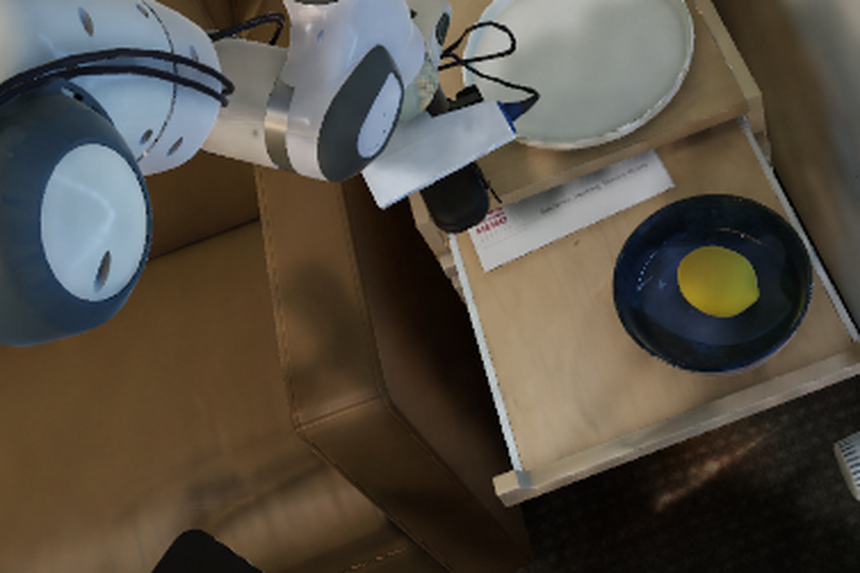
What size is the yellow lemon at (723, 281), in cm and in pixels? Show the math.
Physical size ~ 7.4 cm
Opposite edges: (678, 281), (756, 281)
Apparent size = 756 - 678 = 78 px
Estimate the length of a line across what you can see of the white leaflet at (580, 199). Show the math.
Physical size ~ 22.3 cm
Opposite edges: (474, 247), (663, 163)
Apparent size = sqrt((663 - 474)**2 + (247 - 163)**2) = 207 px
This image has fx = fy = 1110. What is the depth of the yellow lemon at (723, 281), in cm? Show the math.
Depth = focal length * physical size / apparent size = 1110 * 7.4 / 78 = 105.3 cm
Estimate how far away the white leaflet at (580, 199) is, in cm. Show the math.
Depth = focal length * physical size / apparent size = 1110 * 22.3 / 207 = 119.6 cm
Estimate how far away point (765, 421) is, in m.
1.740
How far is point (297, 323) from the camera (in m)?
1.199
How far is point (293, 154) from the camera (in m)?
0.846
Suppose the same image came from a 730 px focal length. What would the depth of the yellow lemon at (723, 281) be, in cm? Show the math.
Depth = focal length * physical size / apparent size = 730 * 7.4 / 78 = 69.3 cm
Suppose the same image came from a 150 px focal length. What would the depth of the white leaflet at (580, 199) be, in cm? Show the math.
Depth = focal length * physical size / apparent size = 150 * 22.3 / 207 = 16.2 cm
